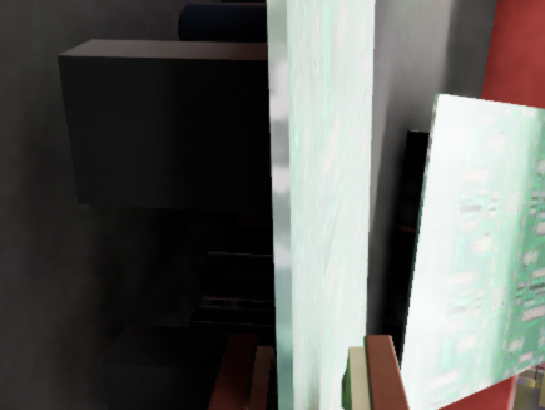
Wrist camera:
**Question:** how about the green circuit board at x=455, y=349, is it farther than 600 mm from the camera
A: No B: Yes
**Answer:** A

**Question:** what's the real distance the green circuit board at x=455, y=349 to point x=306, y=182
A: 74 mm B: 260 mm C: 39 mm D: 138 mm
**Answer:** B

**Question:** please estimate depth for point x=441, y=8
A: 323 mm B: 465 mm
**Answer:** A

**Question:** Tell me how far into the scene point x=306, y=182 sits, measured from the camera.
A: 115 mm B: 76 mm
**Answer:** B

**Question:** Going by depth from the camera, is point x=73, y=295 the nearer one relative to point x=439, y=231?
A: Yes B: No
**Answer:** A

